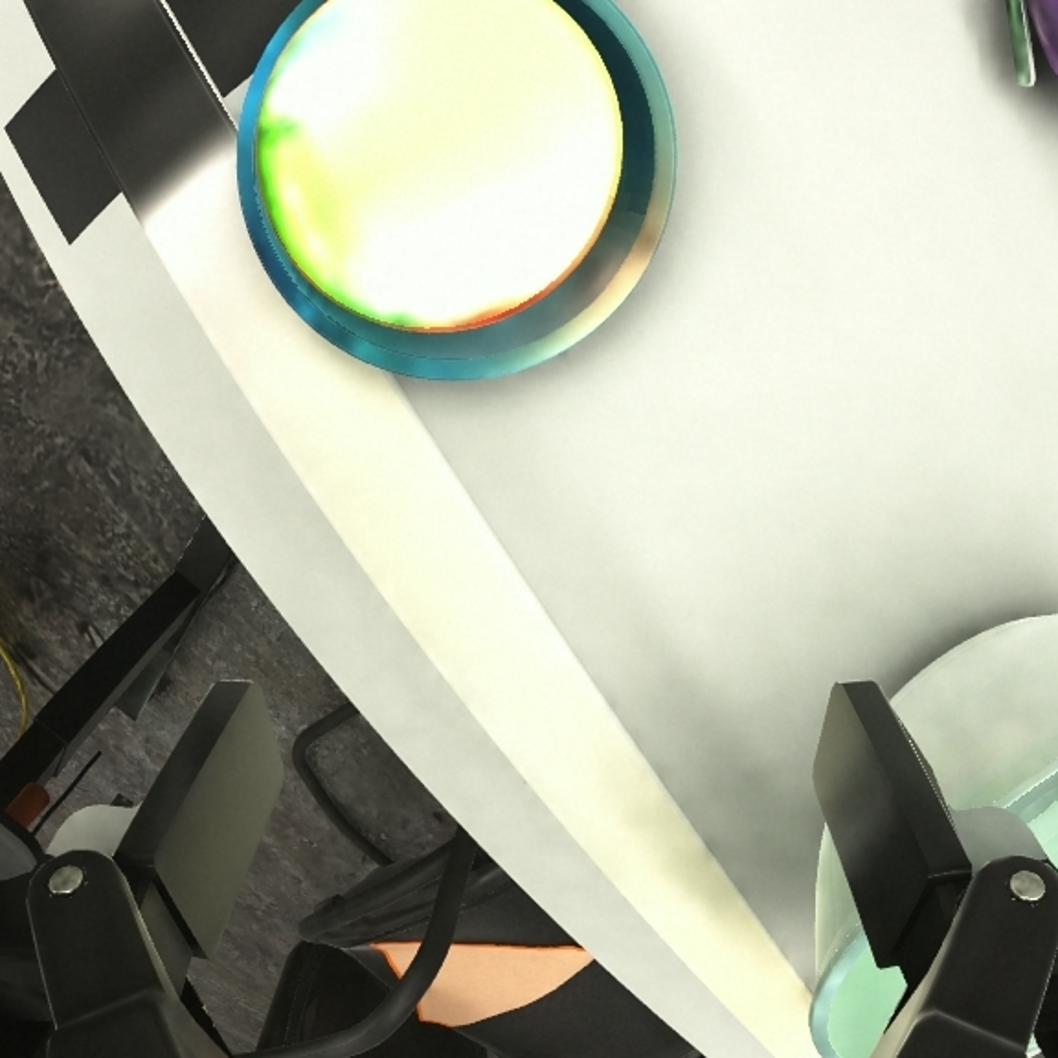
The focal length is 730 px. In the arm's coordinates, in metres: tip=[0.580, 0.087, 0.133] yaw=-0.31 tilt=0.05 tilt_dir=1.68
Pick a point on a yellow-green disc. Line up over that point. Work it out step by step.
Yellow-green disc: at (447, 221)
Spot straight below the gripper: (560, 521)
Offset right in the picture: about -0.019 m
Offset up in the picture: about 0.072 m
Picture right, in the arm's axes = (cos(yaw), sin(yaw)) = (cos(-0.31), sin(-0.31)) = (0.952, -0.305)
Picture up, in the arm's axes = (-sin(yaw), cos(yaw)) = (0.305, 0.952)
Move = offset right * picture right + offset up * picture up = -0.019 * (0.952, -0.305) + 0.072 * (0.305, 0.952) = (0.004, 0.074) m
Goal = tip + move = (0.580, 0.087) + (0.004, 0.074) = (0.584, 0.161) m
Distance to move = sqrt(0.004^2 + 0.074^2) = 0.074 m
Lined up before the move (within 0.02 m)? 0.074 >= 0.02, so no
